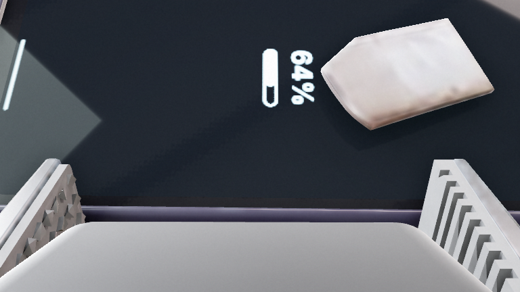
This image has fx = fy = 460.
Among the spot at pixel (338, 103) and the spot at pixel (24, 153), the end effector's fingertips are closer to the spot at pixel (338, 103).
For a straight-on approach to the small flat scrap near (402, 84), shift the end effector 3.7 cm right and 2.0 cm up.
Lining my fingers up with the spot at pixel (202, 180) takes a sideways move of 1.3 cm left.
The small flat scrap near (402, 84) lies ahead of the gripper tips, along the gripper axis, by 2.3 cm.
To be level with the spot at pixel (202, 180), the gripper must still advance 0.9 cm.
